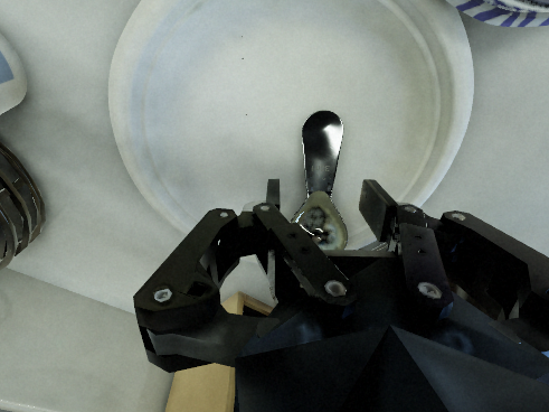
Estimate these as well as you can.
| tool tip to the metal scoop near (324, 131) along axis | 29 mm |
| tool tip to the spot at (225, 5) along axis | 10 mm |
| tool tip to the spot at (462, 203) along axis | 46 mm |
| tool tip to the spot at (179, 134) along axis | 32 mm |
| pre-approach TCP alignment for the metal scoop near (324, 131) | right: 6 mm / up: 32 mm |
